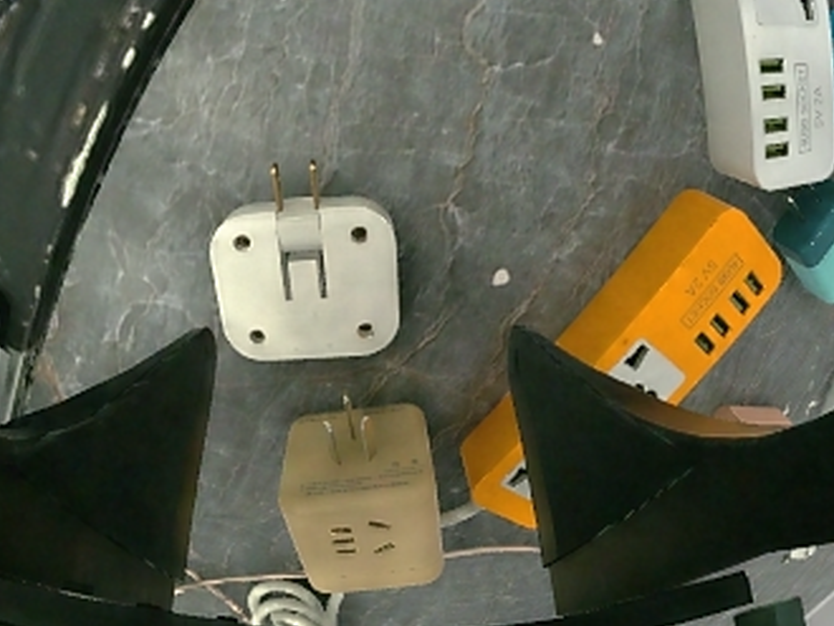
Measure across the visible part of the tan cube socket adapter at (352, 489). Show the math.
True span: about 5.6 cm
Opposite edges: (278, 497), (434, 482)
Span in pixels = sqrt((434 - 278)^2 + (497 - 482)^2) = 157 px
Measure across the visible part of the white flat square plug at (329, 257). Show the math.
True span: about 6.4 cm
Opposite edges: (212, 264), (396, 254)
Span in pixels = sqrt((396 - 212)^2 + (264 - 254)^2) = 184 px
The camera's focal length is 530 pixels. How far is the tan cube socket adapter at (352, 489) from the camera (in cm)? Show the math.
Distance from the camera = focal length * true span / span in pixels = 530 * 5.6 / 157 = 18.9 cm
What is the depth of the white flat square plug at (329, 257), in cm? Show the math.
Distance from the camera = focal length * true span / span in pixels = 530 * 6.4 / 184 = 18.4 cm
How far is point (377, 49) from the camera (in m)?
0.17
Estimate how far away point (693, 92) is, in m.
0.17
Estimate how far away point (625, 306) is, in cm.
18.7
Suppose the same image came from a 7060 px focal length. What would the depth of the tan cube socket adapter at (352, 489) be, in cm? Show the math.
Distance from the camera = focal length * true span / span in pixels = 7060 * 5.6 / 157 = 251.8 cm
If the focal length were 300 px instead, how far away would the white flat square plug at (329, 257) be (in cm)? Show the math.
Distance from the camera = focal length * true span / span in pixels = 300 * 6.4 / 184 = 10.4 cm
